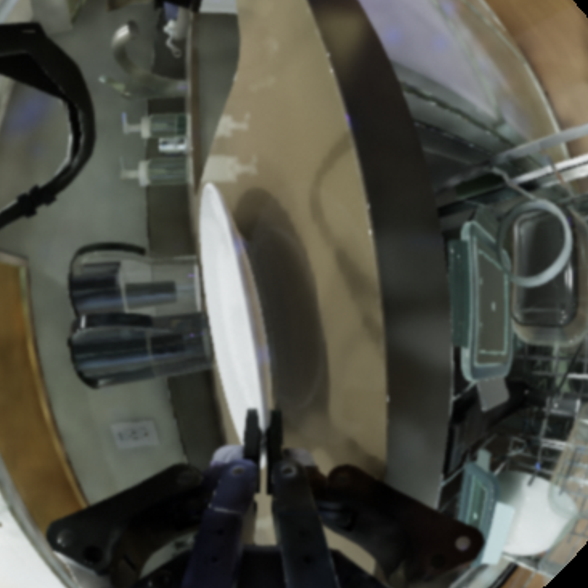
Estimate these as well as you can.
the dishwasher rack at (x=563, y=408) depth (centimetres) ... 21
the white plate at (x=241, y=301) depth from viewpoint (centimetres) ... 11
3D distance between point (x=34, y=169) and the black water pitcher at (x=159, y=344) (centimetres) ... 61
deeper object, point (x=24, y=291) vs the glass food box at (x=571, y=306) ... point (x=24, y=291)
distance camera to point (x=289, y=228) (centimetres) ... 14
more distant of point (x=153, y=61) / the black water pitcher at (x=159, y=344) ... point (x=153, y=61)
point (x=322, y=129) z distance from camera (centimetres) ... 10
